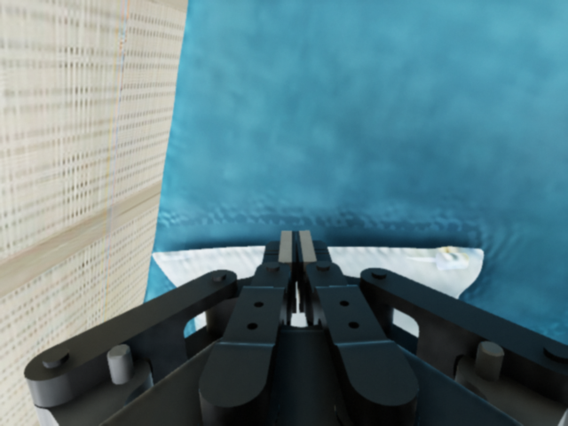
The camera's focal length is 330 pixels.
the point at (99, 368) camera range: 7.6 centimetres
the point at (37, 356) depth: 7.5 centimetres
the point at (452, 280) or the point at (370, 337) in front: the point at (370, 337)
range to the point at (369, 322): 7.7 centimetres
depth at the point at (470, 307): 9.0 centimetres
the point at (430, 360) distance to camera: 9.2 centimetres
